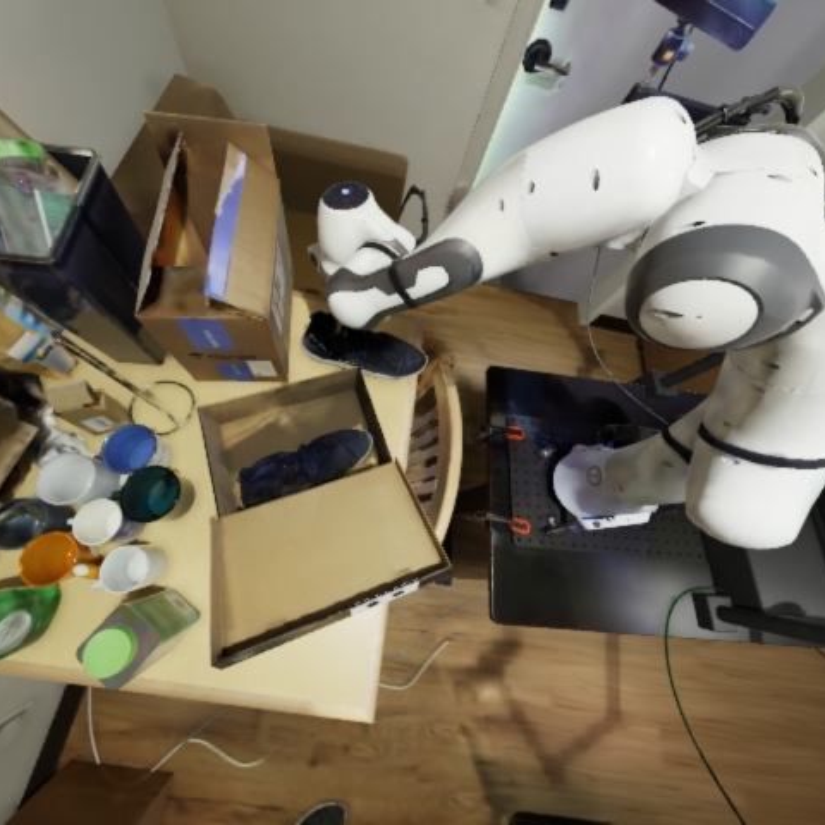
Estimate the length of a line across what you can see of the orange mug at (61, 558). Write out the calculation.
Real size ≈ 9.3 cm
Endpoints: (57, 531), (65, 582)
Size in pixels = √((65 - 57)² + (582 - 531)²) = 52 px
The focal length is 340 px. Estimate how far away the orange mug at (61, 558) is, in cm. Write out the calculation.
Depth = focal length · real size / size in pixels = 340 · 9.3 / 52 = 60.8 cm
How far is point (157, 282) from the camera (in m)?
0.574
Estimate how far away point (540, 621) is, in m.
0.711
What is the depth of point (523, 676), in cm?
135.8
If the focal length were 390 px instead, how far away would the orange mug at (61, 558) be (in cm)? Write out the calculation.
Depth = focal length · real size / size in pixels = 390 · 9.3 / 52 = 69.8 cm
